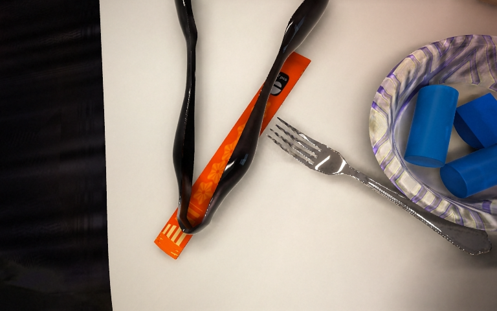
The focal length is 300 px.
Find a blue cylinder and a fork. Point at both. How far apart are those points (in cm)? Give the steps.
Blue cylinder: pixel (427, 141), depth ≈ 22.6 cm
Fork: pixel (469, 236), depth ≈ 23.4 cm
Offset in the image plane ≈ 8.3 cm
Depth offset = 23.4 - 22.6 = 0.8 cm
Total distance = √(offset in the image plane² + depth offset²) = √(8.3² + 0.8²) = 8.3 cm
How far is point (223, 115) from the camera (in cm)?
29.2
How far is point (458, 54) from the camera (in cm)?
23.6
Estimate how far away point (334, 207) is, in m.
0.257
